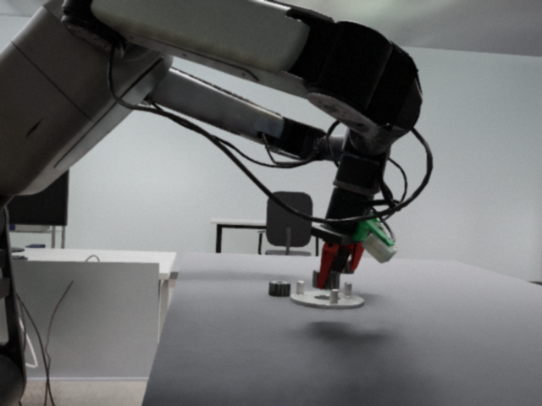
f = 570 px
**The silver carrier plate seen at x=342, y=301 — depth? Answer in a sentence.**
It's about 103.5 centimetres away.

**Measured from the camera, is pixel x=273, y=46 farther than the metal planetary gear seen at x=334, y=282?**
No.

**Which object lies further away from the lens, pixel x=273, y=272 or pixel x=8, y=128? Tell me briefly.**
Farther: pixel x=273, y=272

**i need the depth for pixel x=35, y=79
Answer in a sentence.**
I'd say 83.1 centimetres.

**how far is pixel x=273, y=272 from the silver carrier plate seen at x=342, y=301 in real life
Tell me briefly.**
About 40.9 centimetres apart.

**Tell me the distance from the viewpoint to pixel x=345, y=138. Tell me briefly.**
84.9 centimetres or so.

**How far do you reckon the metal planetary gear seen at x=334, y=282 is from pixel x=345, y=138? Tell me briefly.**
~22.0 centimetres

